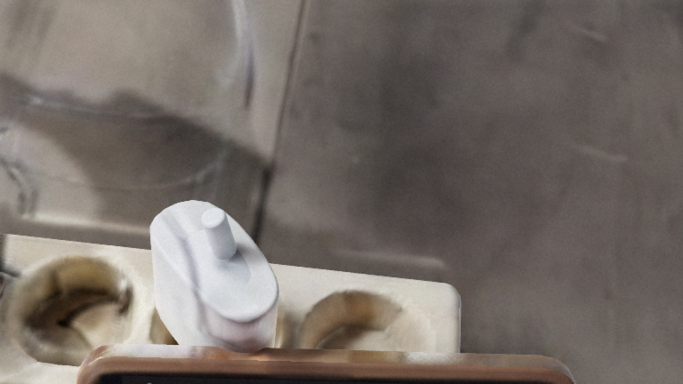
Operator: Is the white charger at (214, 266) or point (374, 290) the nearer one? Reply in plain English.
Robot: Closer: the white charger at (214, 266)
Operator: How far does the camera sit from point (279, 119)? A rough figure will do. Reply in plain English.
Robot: Around 0.47 m.
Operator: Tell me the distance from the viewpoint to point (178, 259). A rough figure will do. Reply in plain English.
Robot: Point (178, 259) sits about 0.32 m away.
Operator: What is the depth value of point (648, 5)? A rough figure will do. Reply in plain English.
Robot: Depth: 0.53 m.
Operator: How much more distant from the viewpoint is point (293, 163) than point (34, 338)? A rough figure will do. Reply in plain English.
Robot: 0.08 m farther.
